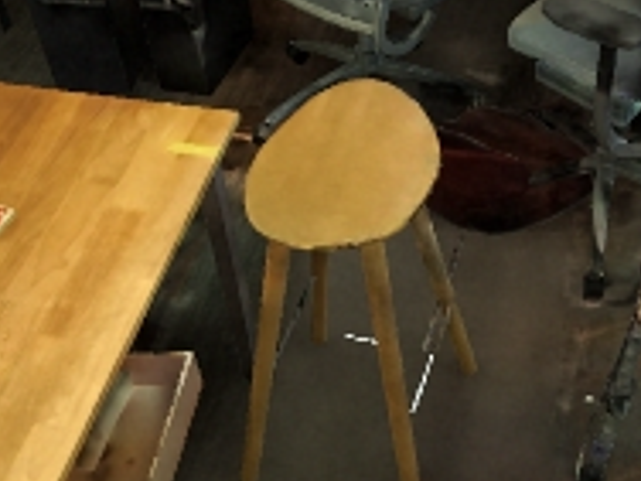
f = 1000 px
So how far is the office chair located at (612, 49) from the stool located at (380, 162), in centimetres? 66 cm
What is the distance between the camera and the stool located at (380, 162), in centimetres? 170 cm
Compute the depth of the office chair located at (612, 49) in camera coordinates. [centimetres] 203 cm
